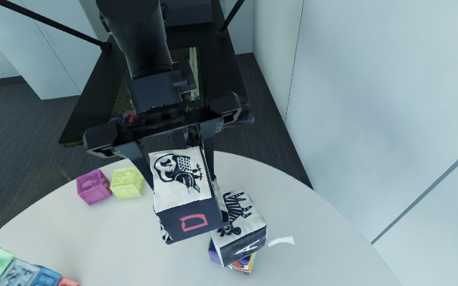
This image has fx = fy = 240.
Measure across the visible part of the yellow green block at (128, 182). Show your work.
Actual span ≈ 8.2 cm
Endpoints: (110, 185), (143, 180)
Apparent span = √((143 - 110)² + (185 - 180)²) = 33 px
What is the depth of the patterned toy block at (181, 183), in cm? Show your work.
Actual span ≈ 10.5 cm
Endpoints: (170, 150), (198, 235)
Apparent span = √((198 - 170)² + (235 - 150)²) = 89 px
Distance = focal length × actual span / apparent span = 240 × 10.5 / 89 = 28.3 cm
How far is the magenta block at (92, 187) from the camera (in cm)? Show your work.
Actual span ≈ 8.4 cm
Endpoints: (77, 194), (108, 181)
Apparent span = √((108 - 77)² + (194 - 181)²) = 34 px
Distance = focal length × actual span / apparent span = 240 × 8.4 / 34 = 59.3 cm
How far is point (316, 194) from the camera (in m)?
0.548
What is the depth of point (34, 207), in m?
0.576
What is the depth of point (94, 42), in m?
1.056
